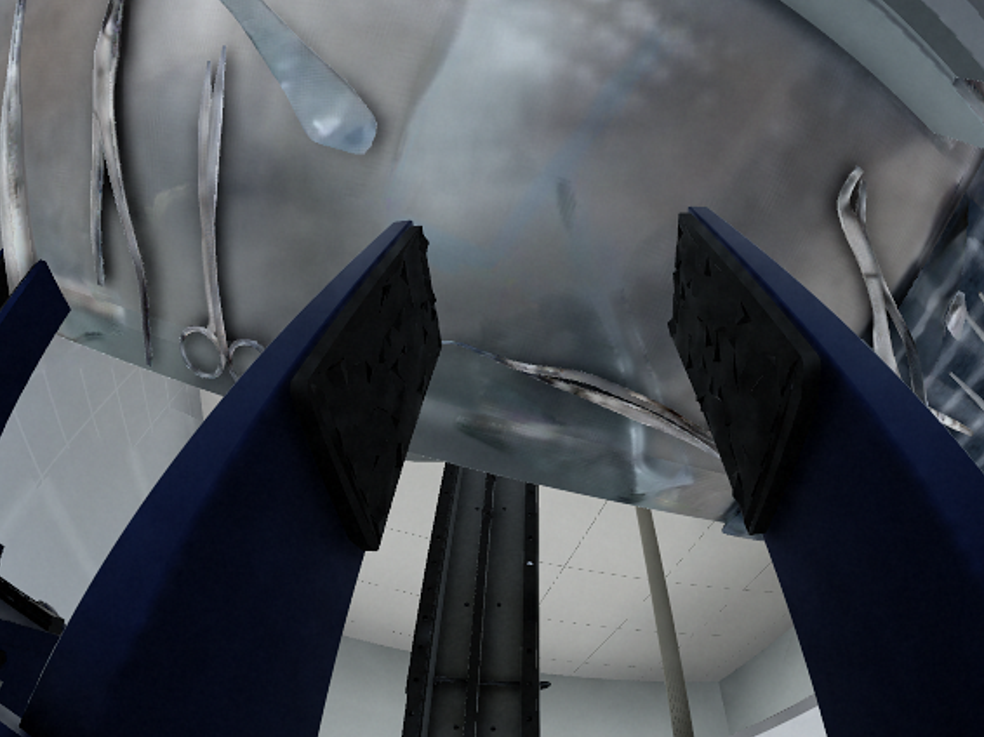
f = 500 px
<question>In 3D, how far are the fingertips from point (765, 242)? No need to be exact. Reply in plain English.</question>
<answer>Around 0.14m, I'd say.</answer>
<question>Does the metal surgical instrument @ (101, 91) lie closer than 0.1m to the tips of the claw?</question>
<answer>no</answer>
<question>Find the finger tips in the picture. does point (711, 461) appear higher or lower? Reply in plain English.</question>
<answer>In the picture, point (711, 461) appears lower than the finger tips.</answer>
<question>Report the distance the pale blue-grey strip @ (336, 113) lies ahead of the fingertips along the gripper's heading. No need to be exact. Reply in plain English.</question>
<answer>0.10m.</answer>
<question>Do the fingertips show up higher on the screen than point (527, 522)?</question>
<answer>Yes.</answer>
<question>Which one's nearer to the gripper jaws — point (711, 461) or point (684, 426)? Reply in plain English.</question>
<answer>That would be point (684, 426).</answer>
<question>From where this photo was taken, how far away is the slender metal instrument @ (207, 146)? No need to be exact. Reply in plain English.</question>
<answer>Approximately 0.15m.</answer>
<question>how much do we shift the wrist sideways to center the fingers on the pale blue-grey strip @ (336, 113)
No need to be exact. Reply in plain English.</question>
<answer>0.08m to the left.</answer>
